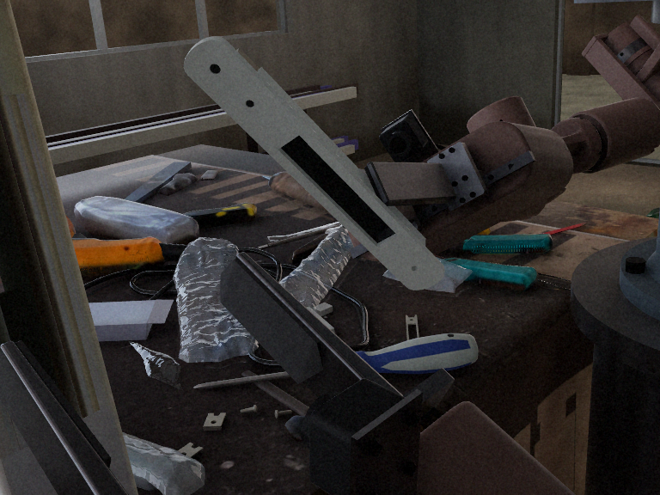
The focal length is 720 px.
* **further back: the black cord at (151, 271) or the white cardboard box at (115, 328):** The black cord
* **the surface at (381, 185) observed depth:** 0.399 m
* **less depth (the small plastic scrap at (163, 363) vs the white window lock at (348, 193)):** The white window lock
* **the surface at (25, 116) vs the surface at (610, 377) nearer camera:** The surface at (25, 116)
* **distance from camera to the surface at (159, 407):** 0.631 m
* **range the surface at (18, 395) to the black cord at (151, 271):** 0.717 m
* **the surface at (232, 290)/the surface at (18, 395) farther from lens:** The surface at (232, 290)
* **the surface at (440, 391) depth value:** 0.253 m
